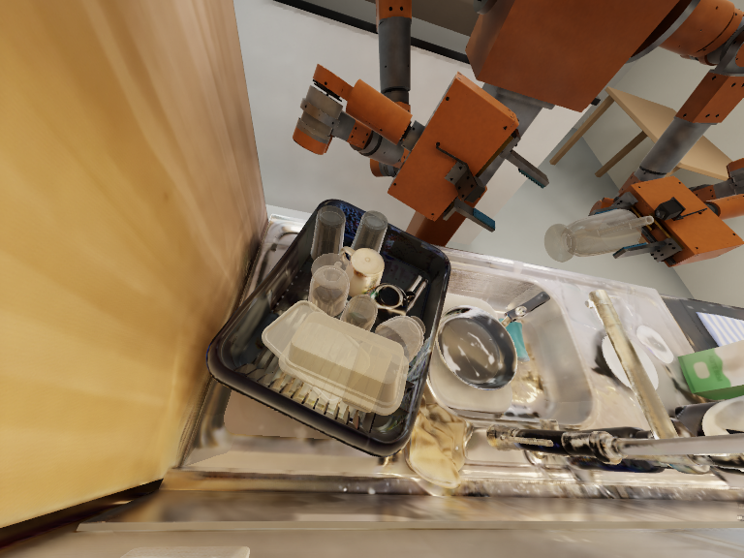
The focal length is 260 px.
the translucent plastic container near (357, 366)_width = 0.103 meters
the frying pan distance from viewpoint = 0.656 meters
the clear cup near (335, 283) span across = 0.067 meters
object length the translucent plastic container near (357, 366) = 0.185 meters
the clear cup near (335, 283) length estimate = 0.106 meters
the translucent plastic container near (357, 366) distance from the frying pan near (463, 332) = 0.398 meters
